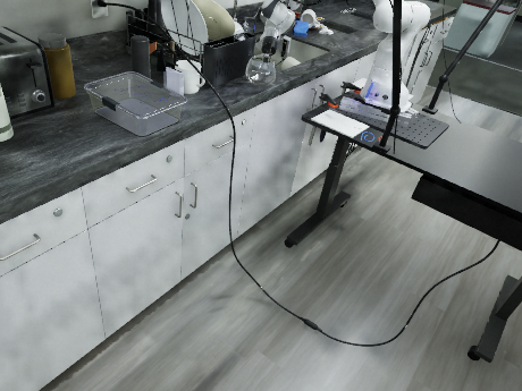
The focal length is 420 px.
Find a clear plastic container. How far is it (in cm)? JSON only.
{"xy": [119, 100], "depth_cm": 124.5}
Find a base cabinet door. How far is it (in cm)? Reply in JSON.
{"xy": [121, 268], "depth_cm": 143.8}
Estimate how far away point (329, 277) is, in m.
2.095
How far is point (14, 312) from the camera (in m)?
1.141
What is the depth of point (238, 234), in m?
2.079
